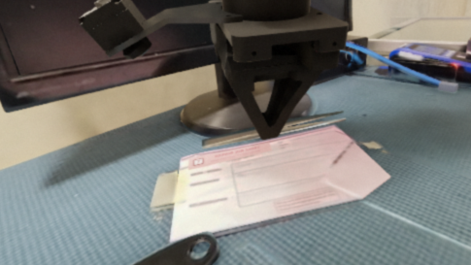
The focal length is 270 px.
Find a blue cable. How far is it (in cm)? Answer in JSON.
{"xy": [446, 85], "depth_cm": 36.7}
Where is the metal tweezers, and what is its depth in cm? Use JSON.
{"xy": [217, 141], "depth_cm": 21.2}
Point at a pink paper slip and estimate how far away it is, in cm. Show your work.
Location: (258, 192)
Endpoints: (150, 205), (368, 156)
Apparent span = √((368 - 150)² + (205 - 156)²) = 223 px
Actual span ≈ 17.7 cm
Depth = focal length × actual span / apparent span = 270 × 17.7 / 223 = 21.4 cm
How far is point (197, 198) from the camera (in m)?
0.194
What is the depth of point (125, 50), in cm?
15.7
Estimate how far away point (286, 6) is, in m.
0.151
